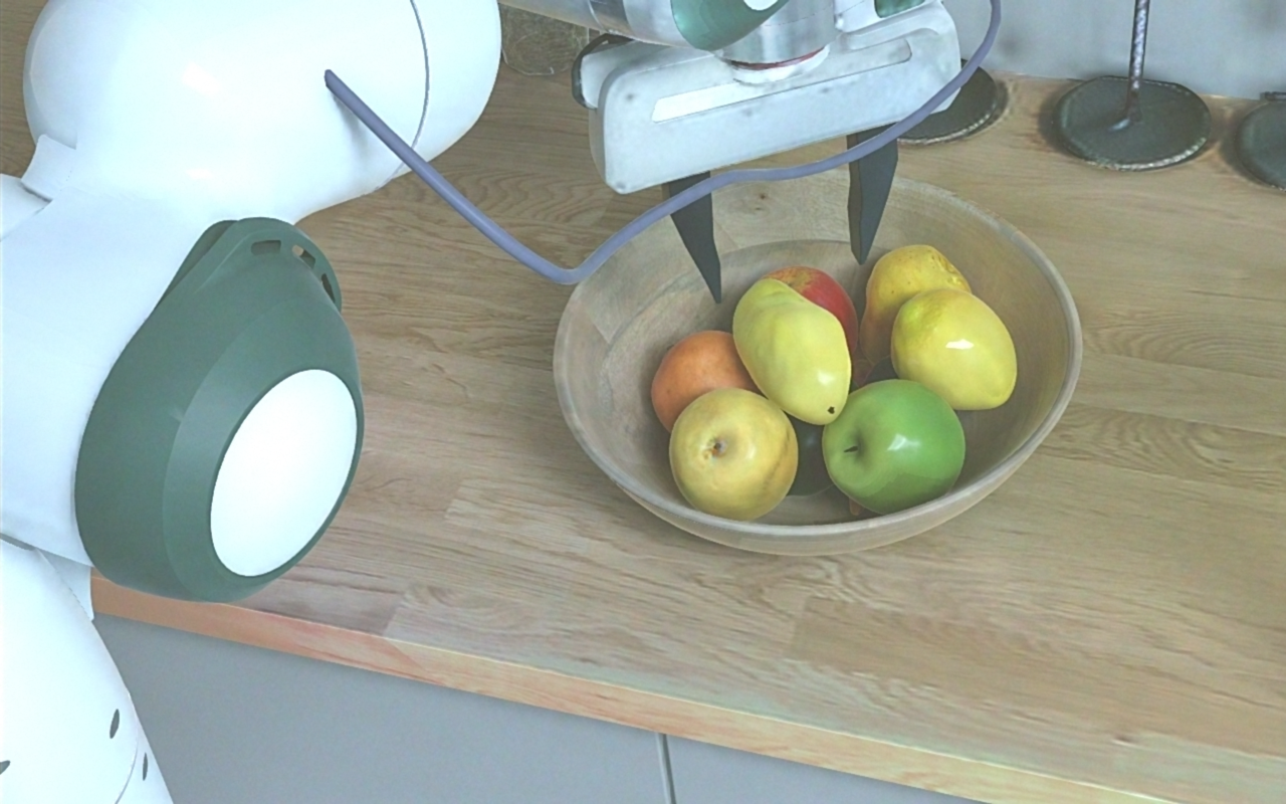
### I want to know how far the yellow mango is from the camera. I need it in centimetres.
118.9 cm

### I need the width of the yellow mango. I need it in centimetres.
6.2 cm

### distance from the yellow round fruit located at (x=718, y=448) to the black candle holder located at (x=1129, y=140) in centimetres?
51.3 cm

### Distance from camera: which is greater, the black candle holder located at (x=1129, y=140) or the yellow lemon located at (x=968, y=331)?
The black candle holder

